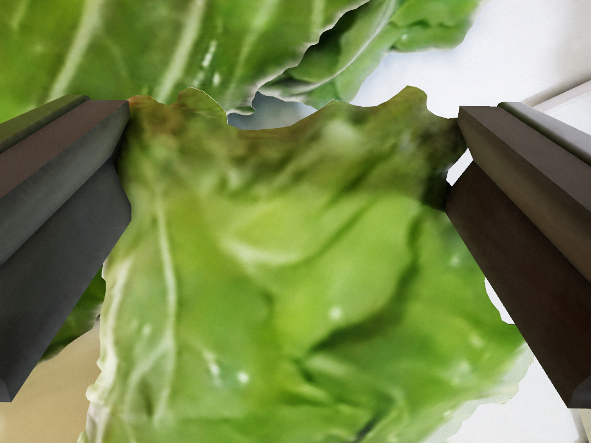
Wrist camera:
Query: please estimate depth for the spot at (451,45)
No need to be exact. Use a full sentence.
Result: Measured from the camera, the spot at (451,45) is 16 cm away.
Query: I'd like the distance from the camera to the spot at (472,184). No need to be exact. Use a full sentence.
Result: The spot at (472,184) lies at roughly 9 cm from the camera.
Query: Looking at this photo, what's the depth of the spot at (250,359)? No need to be exact. Use a full sentence.
Result: The camera is separated from the spot at (250,359) by 10 cm.
